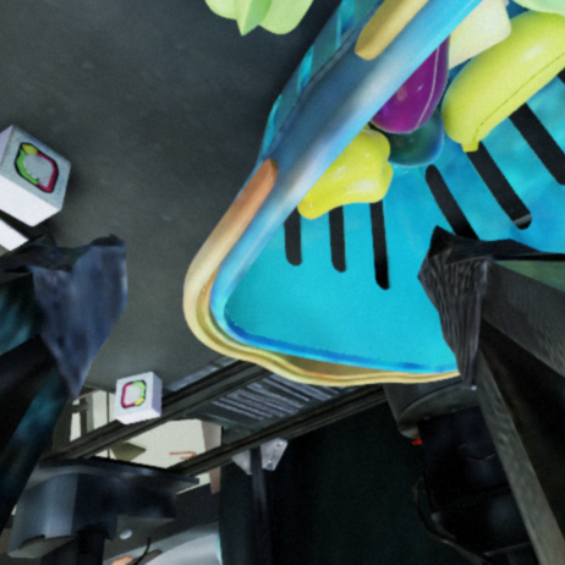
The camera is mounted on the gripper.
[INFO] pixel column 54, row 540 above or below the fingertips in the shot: below
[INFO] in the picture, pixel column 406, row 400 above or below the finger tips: below
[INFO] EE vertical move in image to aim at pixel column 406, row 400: down
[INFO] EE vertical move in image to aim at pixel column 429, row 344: down
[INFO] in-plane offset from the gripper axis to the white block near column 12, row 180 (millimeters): left by 143 / down by 49
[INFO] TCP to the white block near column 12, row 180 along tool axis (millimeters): 148
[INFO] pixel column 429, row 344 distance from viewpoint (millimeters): 300
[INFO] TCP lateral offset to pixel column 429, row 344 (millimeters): right by 71
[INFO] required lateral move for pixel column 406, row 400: right
